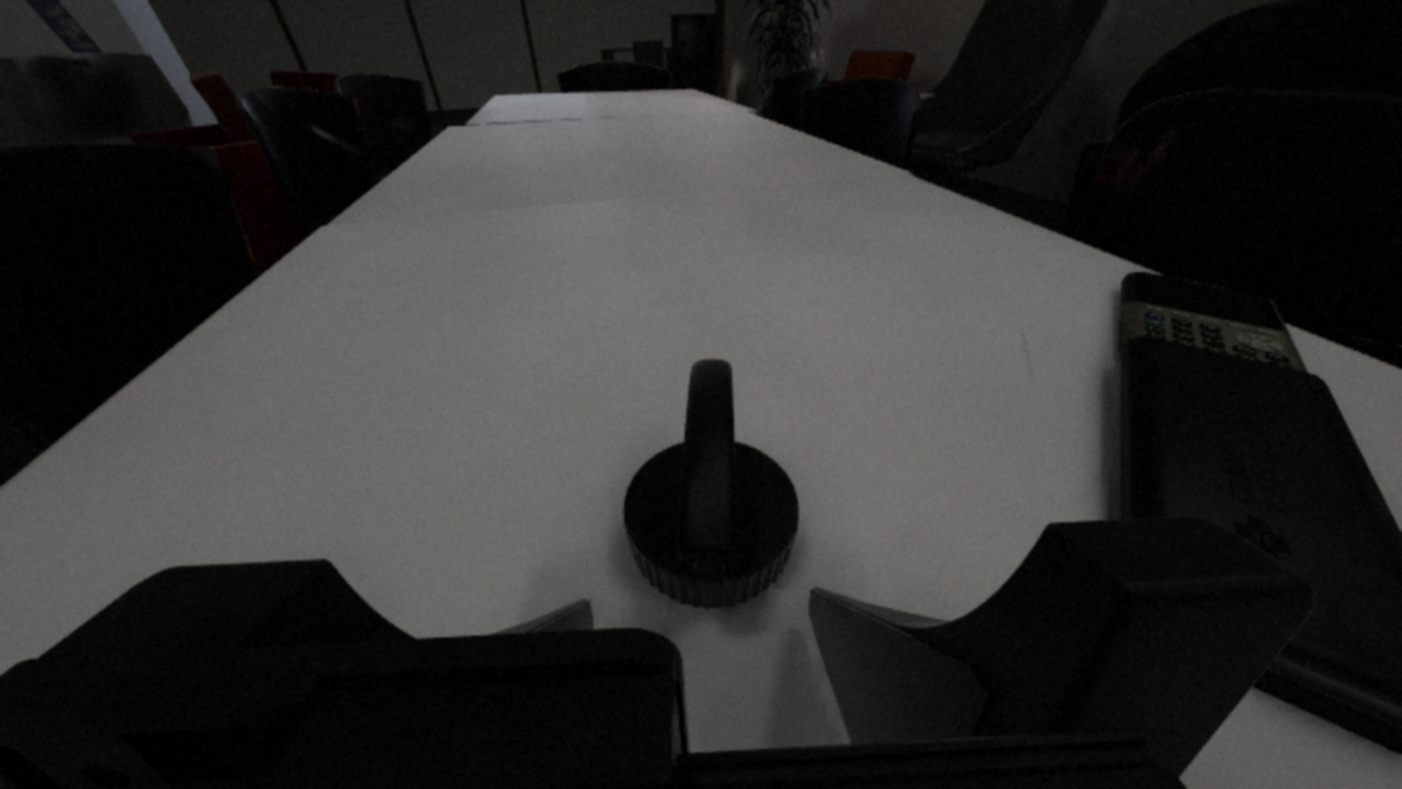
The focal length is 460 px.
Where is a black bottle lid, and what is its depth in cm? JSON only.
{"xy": [723, 526], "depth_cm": 12.5}
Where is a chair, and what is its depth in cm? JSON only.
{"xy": [296, 136], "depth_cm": 110.8}
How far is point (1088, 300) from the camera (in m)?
0.35
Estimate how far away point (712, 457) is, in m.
0.14
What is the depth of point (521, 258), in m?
0.44
